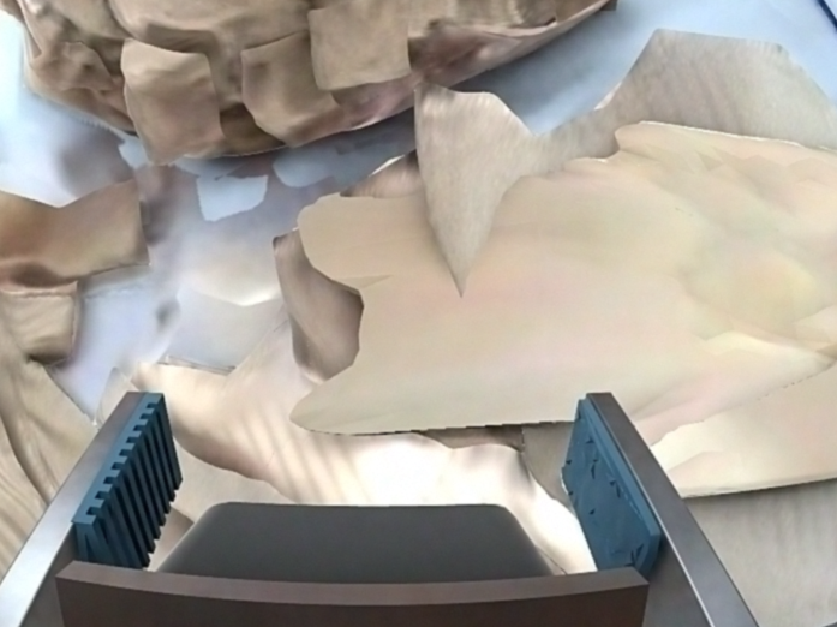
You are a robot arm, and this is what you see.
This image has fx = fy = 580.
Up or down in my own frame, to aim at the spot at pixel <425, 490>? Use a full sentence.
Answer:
Seen from the hand camera, aiming at the spot at pixel <425, 490> calls for a shift down.
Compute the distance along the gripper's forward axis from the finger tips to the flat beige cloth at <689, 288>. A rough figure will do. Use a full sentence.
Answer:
Only counting the approach direction, the flat beige cloth at <689, 288> is forward of the fingertip plane by 12 centimeters.
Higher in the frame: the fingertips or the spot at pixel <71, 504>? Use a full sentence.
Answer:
In the frame, the fingertips appear higher than the spot at pixel <71, 504>.
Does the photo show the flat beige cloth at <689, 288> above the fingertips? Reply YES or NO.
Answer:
YES.
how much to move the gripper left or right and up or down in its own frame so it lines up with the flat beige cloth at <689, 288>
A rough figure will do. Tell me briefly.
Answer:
Move 14 centimeters to the right and 1 centimeter down.
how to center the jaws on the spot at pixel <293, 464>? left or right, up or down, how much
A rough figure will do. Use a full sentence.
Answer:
To center the spot at pixel <293, 464> on the tool axis, the gripper moves 4 centimeters to the left and 12 centimeters down.
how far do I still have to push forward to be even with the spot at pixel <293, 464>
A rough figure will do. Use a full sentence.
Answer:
Ignoring sideways offset, the spot at pixel <293, 464> is ahead of the fingertips along the gripper's pointing direction by 14 centimeters.
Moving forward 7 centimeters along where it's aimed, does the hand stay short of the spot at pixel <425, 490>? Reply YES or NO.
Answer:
YES
